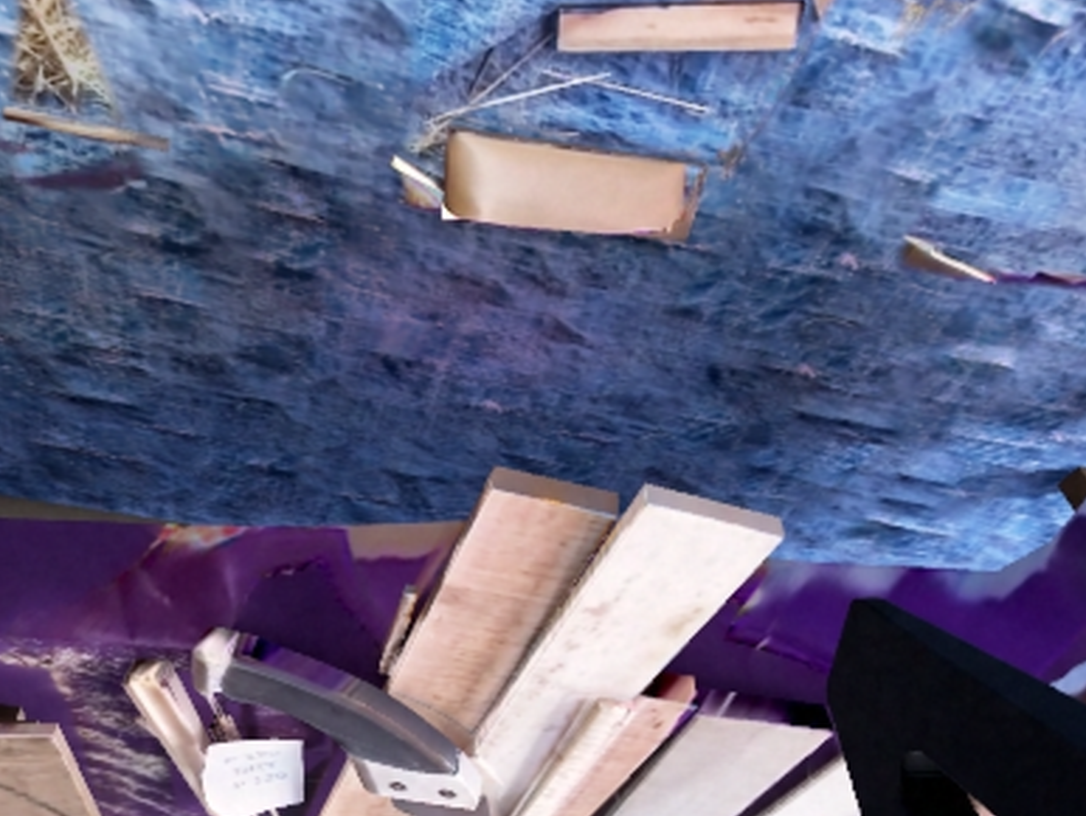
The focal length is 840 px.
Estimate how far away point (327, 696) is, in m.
0.40
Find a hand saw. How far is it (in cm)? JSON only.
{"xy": [296, 682], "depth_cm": 39.2}
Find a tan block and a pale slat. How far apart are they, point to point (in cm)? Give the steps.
Tan block: pixel (578, 173), depth ~ 78.6 cm
Pale slat: pixel (752, 747), depth ~ 43.0 cm
Difference in the image plane ~ 39.8 cm
Depth difference = 78.6 - 43.0 = 35.6 cm
Distance = sqrt(difference in the image plane**2 + depth difference**2) = sqrt(39.8**2 + 35.6**2) = 53.4 cm
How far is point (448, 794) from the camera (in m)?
0.45
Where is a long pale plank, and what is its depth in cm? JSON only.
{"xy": [609, 651], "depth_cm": 36.4}
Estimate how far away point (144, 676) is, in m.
0.42
